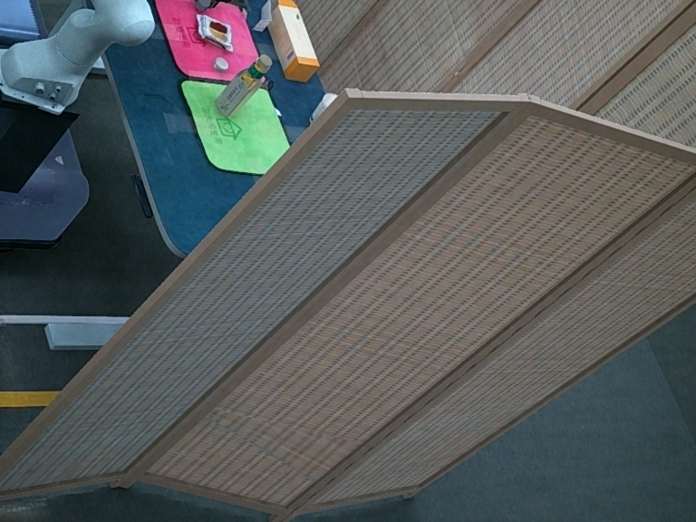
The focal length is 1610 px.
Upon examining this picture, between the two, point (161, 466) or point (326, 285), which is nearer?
point (326, 285)

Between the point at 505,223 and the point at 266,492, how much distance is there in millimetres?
1241

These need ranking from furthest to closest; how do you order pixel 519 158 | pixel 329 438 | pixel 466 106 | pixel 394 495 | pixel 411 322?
1. pixel 394 495
2. pixel 329 438
3. pixel 411 322
4. pixel 519 158
5. pixel 466 106

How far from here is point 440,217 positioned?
348.2cm

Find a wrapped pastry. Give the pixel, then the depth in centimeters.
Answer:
(218, 35), 432.4 centimeters

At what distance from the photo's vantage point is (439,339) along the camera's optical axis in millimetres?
3898

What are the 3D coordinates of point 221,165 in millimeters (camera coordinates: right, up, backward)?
(-320, 242, -4084)

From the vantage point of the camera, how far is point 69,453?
3914 mm

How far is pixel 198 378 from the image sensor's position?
3.82 metres

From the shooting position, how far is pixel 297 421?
411.8 centimetres

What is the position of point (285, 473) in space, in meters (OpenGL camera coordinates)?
(-0.169, -0.569, -4.319)

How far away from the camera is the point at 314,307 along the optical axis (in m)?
3.68

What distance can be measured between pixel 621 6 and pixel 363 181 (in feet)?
4.31

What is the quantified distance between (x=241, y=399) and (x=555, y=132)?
1.15 meters

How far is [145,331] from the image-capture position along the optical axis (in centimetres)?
343.0

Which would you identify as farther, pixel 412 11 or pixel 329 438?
pixel 412 11

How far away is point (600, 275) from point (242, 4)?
1.36 meters

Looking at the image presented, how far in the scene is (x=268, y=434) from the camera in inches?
163.45
